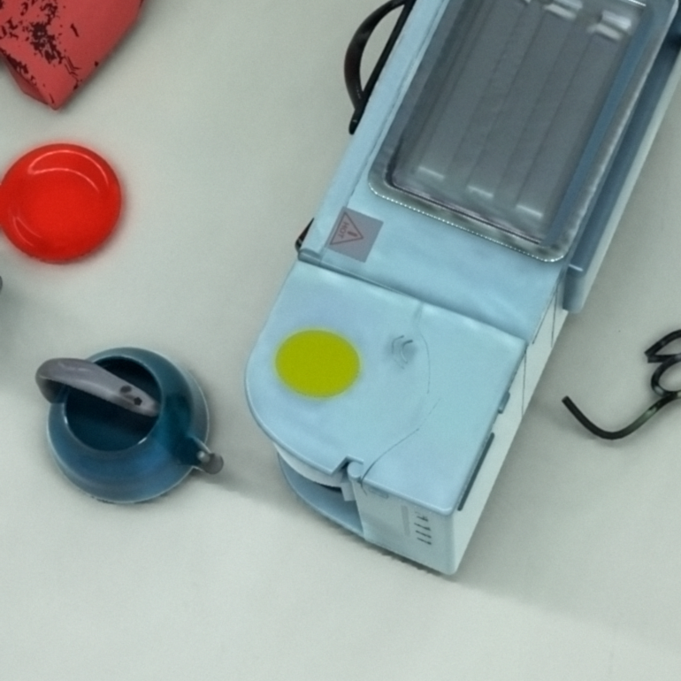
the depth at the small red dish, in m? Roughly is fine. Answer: 2.0
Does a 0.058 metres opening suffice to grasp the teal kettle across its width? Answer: No
